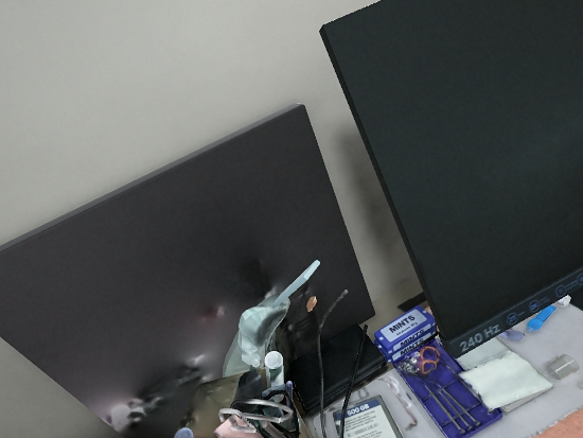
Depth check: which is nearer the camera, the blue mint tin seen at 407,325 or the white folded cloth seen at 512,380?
white folded cloth

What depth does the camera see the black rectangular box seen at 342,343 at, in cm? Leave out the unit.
51.8

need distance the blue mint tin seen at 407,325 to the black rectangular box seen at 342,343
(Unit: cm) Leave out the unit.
10.3

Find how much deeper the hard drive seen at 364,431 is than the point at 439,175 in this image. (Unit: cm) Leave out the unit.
11.6

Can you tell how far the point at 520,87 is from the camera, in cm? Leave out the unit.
31.0

